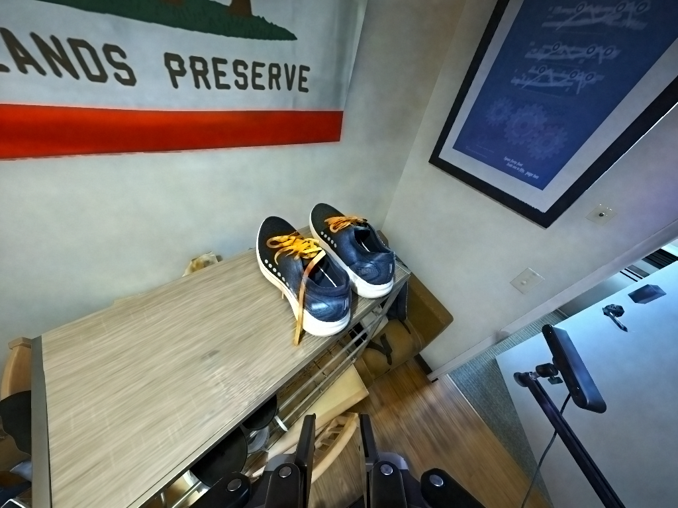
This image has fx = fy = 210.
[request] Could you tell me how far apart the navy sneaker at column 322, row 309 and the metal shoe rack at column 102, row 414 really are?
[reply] 31.0 cm
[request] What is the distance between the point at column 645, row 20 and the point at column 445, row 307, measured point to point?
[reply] 125.8 cm
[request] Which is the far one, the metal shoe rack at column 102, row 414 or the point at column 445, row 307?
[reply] The point at column 445, row 307
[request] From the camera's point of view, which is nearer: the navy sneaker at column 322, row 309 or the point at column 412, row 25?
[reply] The navy sneaker at column 322, row 309
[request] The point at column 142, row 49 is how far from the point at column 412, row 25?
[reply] 93.3 cm
